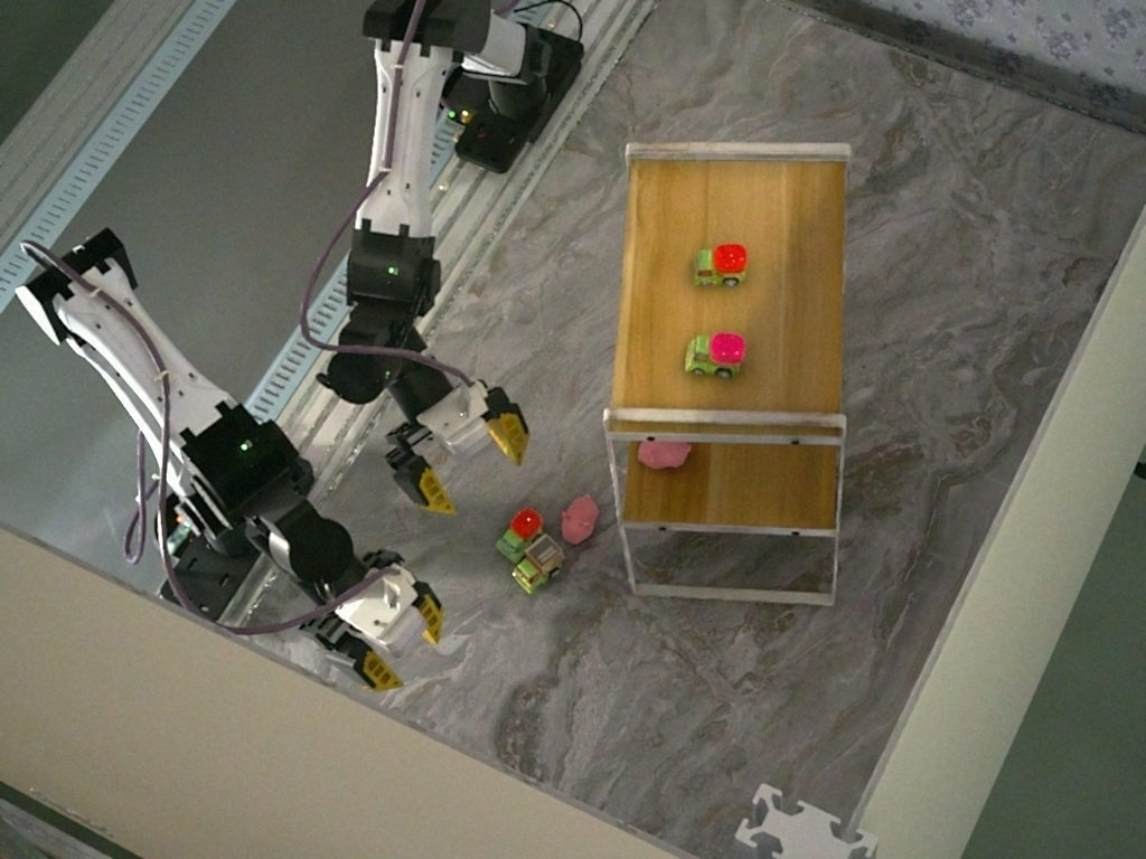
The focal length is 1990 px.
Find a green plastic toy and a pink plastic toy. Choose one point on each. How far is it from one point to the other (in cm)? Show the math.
Green plastic toy: at (528, 535), depth: about 201.7 cm
Pink plastic toy: at (572, 522), depth: about 202.4 cm
Offset across the image: about 4.6 cm
Depth offset = 202.4 - 201.7 = 0.7 cm
Straight-line distance = sqrt(offset across the image^2 + depth offset^2) = sqrt(4.6^2 + 0.7^2) = 4.7 cm
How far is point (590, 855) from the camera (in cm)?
100.9
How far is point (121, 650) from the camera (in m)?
1.16
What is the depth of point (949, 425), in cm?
206.4
